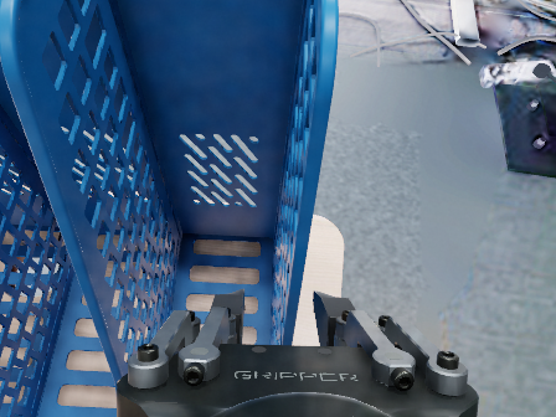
Which object has the greater depth, the surface at <96, 60> or the surface at <36, 340>?
surface at <36, 340>
What's the distance between the surface at <96, 60> and the surface at <161, 71> (millimeters)?
51
I'm wondering how far the surface at <416, 415> is from the surface at <148, 49>. (in millimeters)
186
